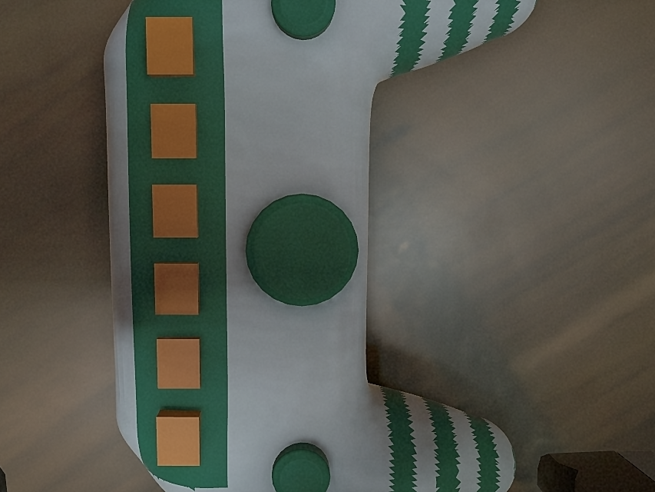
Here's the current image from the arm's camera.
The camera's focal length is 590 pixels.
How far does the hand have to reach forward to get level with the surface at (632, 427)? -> About 96 mm
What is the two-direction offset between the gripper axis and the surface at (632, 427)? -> Right by 112 mm and down by 29 mm
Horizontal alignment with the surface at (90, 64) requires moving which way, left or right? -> Left
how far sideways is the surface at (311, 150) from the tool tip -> Right by 8 mm
